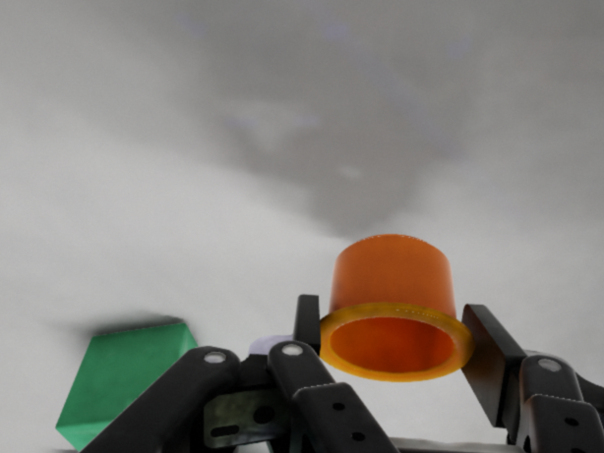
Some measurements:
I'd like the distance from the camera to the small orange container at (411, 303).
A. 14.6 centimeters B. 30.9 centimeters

A

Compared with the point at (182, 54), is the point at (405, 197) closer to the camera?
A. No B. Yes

A

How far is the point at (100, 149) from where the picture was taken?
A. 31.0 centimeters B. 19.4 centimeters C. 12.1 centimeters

B

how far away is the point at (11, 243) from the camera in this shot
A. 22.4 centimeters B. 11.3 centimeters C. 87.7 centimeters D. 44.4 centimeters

A

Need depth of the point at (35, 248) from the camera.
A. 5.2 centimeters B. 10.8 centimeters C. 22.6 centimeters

C

